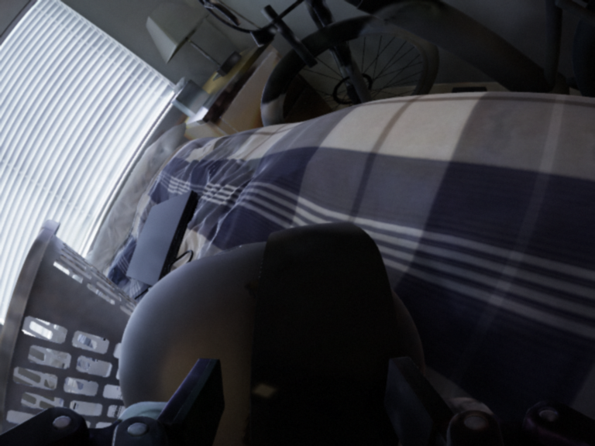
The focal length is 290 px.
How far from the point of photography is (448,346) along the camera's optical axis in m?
0.174

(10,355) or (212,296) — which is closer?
(212,296)

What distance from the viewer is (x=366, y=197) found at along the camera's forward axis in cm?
26.8

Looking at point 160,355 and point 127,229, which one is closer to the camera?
point 160,355

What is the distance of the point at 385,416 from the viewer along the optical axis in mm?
87

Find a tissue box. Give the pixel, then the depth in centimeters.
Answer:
(189,100), 108.3 centimeters

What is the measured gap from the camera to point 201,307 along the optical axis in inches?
5.42

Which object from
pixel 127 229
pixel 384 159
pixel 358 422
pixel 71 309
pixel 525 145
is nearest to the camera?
pixel 358 422

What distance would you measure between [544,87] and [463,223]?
686 mm

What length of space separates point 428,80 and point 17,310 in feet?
4.265

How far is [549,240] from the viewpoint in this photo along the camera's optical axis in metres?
0.135

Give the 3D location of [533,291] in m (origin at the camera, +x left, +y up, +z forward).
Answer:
(-0.146, -0.042, 0.134)

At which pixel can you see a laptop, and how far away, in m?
(174,215), 0.620 m

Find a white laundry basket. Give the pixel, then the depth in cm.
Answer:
[81,314], 28.4 cm

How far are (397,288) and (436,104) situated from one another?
0.177 meters

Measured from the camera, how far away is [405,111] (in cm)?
26.4

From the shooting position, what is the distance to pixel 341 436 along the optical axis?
3.39 inches

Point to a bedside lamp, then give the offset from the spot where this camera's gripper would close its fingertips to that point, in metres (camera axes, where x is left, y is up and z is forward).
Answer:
[184, 23], offset (0.494, 0.926, 0.897)

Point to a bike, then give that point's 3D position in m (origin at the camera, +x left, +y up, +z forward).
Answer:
(435, 22), at (-0.299, 0.435, 0.472)

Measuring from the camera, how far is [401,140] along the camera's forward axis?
0.247m

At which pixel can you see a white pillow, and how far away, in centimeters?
(124, 217), 99.4 centimeters

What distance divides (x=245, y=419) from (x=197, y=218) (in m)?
0.413

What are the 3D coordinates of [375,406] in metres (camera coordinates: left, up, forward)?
(-0.028, -0.067, 0.089)
